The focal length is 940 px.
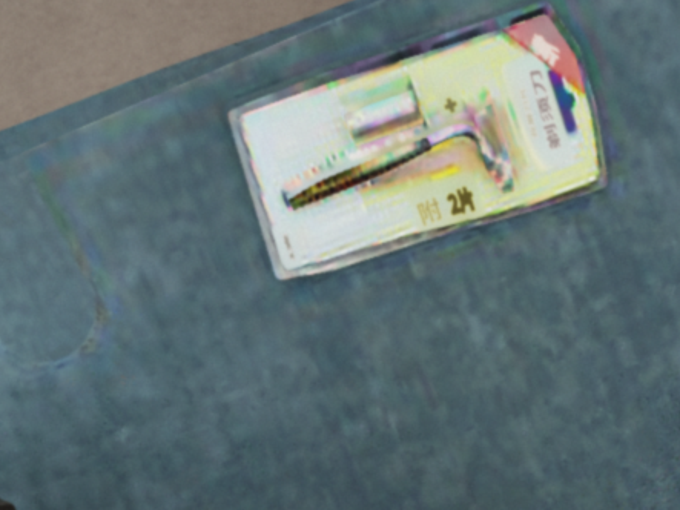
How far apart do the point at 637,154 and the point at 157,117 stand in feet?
0.889

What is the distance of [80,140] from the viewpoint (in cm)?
53.9

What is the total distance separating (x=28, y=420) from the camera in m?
0.523

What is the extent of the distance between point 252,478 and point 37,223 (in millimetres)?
186

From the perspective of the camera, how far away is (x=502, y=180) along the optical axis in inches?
19.97

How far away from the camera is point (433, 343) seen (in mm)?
513

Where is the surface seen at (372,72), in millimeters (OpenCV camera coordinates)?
(19, -102, 526)

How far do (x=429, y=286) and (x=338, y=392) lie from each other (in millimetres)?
77

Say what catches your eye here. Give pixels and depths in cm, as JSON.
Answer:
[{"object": "yellow blister package", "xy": [412, 128], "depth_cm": 51.9}]

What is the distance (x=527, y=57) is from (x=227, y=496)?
0.963 feet

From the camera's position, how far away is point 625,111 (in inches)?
20.47

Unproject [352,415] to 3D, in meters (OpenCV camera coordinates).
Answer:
(0.007, 0.088, 0.512)

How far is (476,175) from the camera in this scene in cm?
51.6

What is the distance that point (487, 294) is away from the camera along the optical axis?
514 millimetres

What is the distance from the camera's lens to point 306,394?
51.5 centimetres
